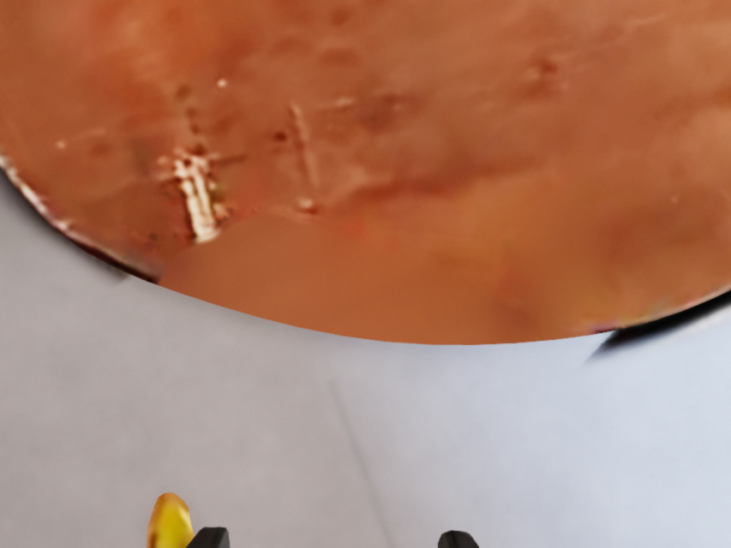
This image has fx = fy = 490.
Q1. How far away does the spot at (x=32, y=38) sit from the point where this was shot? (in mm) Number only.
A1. 175

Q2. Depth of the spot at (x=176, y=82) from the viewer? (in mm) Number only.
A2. 176

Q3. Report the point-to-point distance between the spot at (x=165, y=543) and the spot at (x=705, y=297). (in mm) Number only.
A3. 208

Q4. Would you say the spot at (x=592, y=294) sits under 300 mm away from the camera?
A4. Yes

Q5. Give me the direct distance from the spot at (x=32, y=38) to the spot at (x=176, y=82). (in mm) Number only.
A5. 57

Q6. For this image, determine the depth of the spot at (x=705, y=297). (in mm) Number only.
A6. 177

